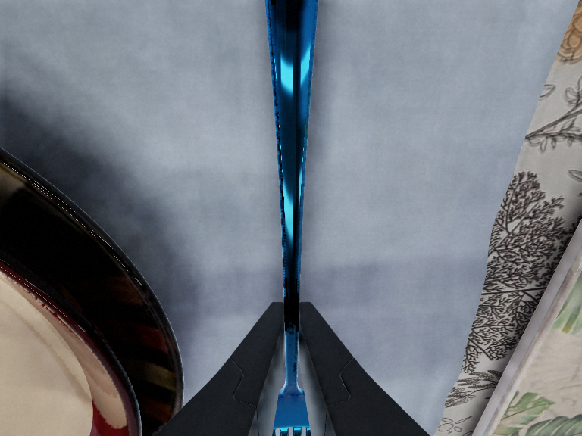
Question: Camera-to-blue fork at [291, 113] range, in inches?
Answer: 4.1 inches

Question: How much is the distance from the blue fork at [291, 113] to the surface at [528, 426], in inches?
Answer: 9.1 inches

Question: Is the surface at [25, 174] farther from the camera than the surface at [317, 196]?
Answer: no

